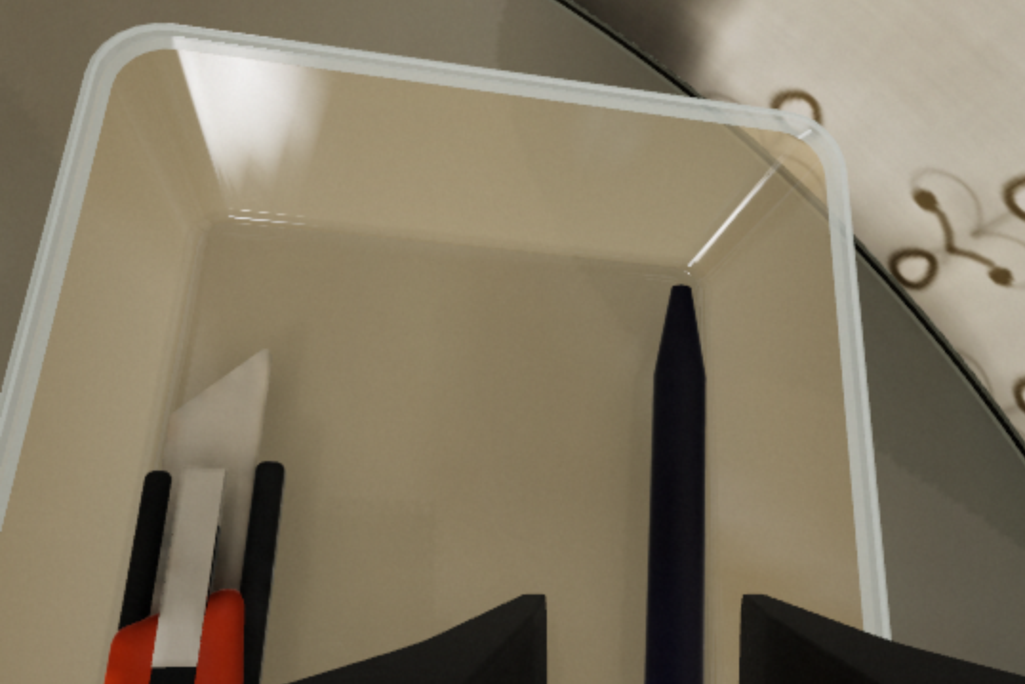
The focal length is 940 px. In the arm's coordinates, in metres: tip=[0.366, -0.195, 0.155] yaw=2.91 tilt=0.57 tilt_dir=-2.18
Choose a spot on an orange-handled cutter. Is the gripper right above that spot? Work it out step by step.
Orange-handled cutter: pixel (193, 534)
Going straight down, the gripper lands at: (551, 645)
Error right in the image ~ -0.057 m
Error up in the image ~ 0.015 m
Image right, in the arm's axes = (cos(yaw), sin(yaw)) = (cos(2.91), sin(2.91)) = (-0.973, 0.230)
Image up, in the arm's axes = (-sin(yaw), cos(yaw)) = (-0.230, -0.973)
Move = error right * image right + error up * image up = -0.057 * (-0.973, 0.230) + 0.015 * (-0.230, -0.973) = (0.052, -0.028) m
Target = tip + move = (0.366, -0.195) + (0.052, -0.028) = (0.418, -0.223) m
Length of the move = sqrt(0.052**2 + (-0.028)**2) = 0.059 m
Lined up (within 0.02 m)? 0.059 >= 0.02, so no
